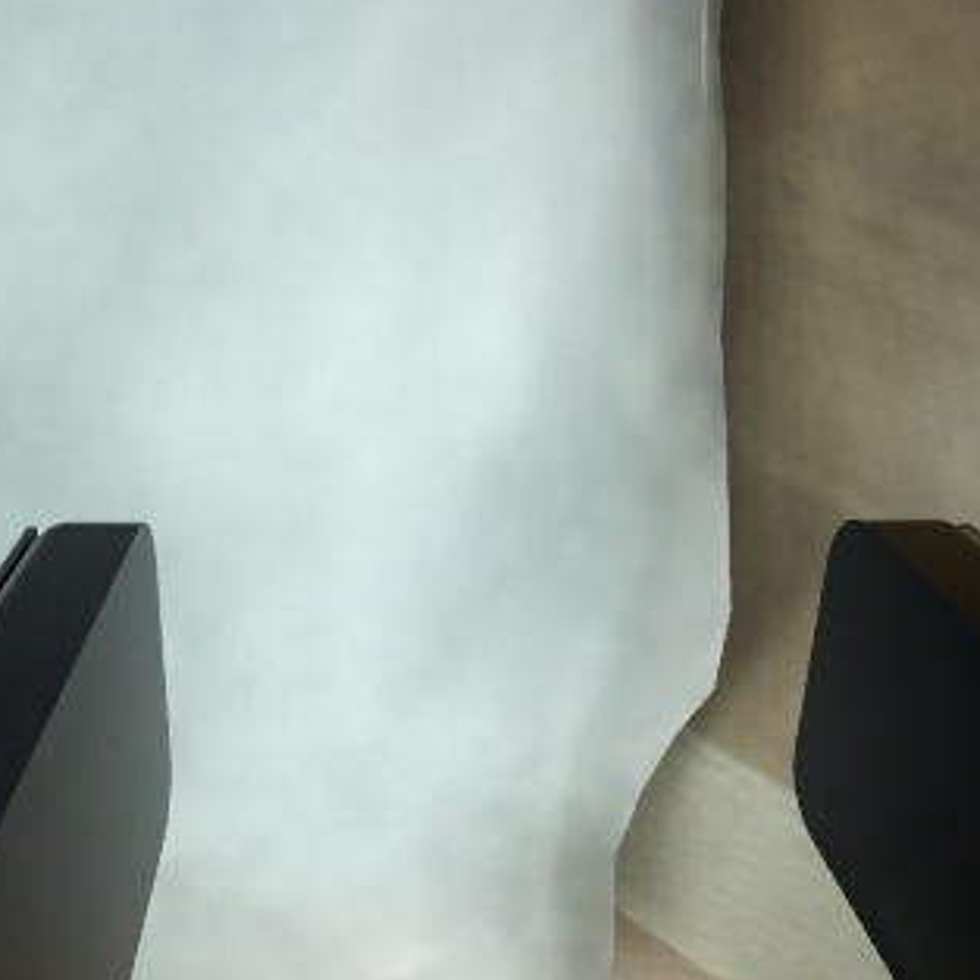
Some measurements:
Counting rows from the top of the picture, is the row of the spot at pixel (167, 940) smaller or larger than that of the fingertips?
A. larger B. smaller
A
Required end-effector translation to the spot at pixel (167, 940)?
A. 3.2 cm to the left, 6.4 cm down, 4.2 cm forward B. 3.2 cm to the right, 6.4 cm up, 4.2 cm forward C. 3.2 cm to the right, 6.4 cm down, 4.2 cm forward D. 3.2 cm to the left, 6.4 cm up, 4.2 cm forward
A
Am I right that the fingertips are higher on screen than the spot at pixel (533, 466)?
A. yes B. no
B
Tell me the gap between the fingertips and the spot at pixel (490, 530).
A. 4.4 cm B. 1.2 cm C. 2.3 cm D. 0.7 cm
C
